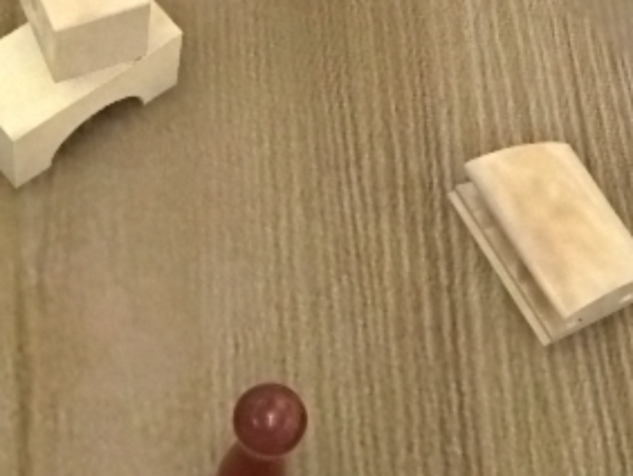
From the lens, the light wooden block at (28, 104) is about 47.4 centimetres away.
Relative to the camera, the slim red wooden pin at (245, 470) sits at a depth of 42.6 centimetres.
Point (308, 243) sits 50.0 centimetres from the camera.
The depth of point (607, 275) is 47.4 centimetres.
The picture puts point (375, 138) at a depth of 51.8 centimetres.
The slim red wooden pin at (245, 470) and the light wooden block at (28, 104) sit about 12.4 centimetres from each other.
